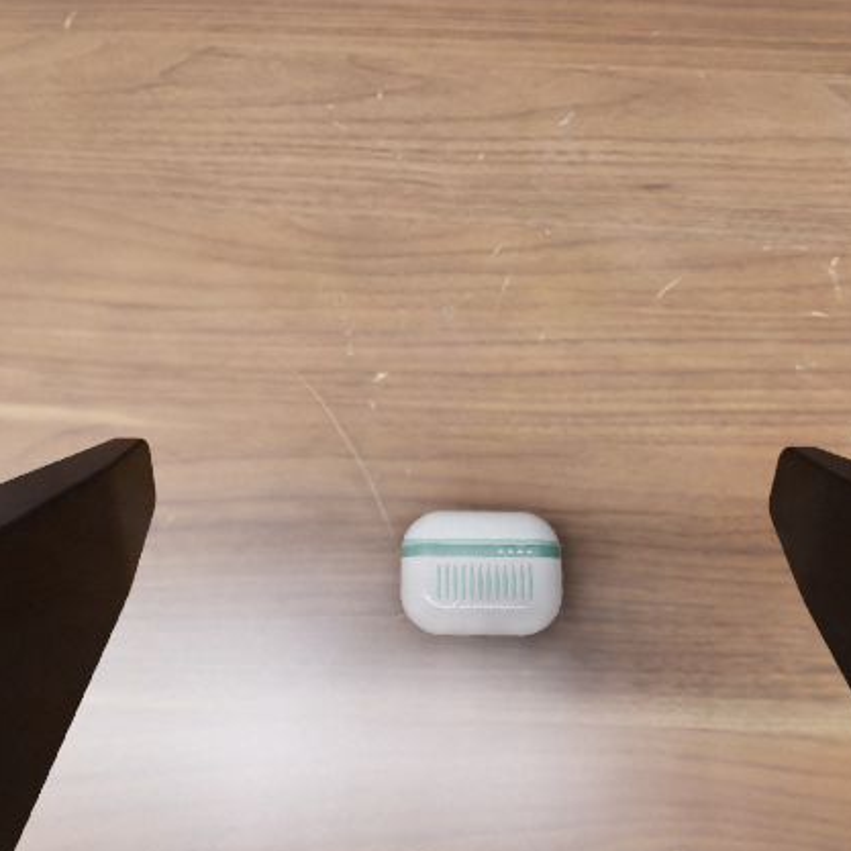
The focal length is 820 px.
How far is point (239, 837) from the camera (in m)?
0.29
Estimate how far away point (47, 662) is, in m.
0.09
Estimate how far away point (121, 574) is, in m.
0.10
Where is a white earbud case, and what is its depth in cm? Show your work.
Position in the image: (505, 592)
Edges: (402, 572), (561, 572)
Span in the image = 561 − 402 = 159 px
Actual span ≈ 5.8 cm
Depth = focal length × actual span ÷ span in the image = 820 × 5.8 ÷ 159 = 29.9 cm
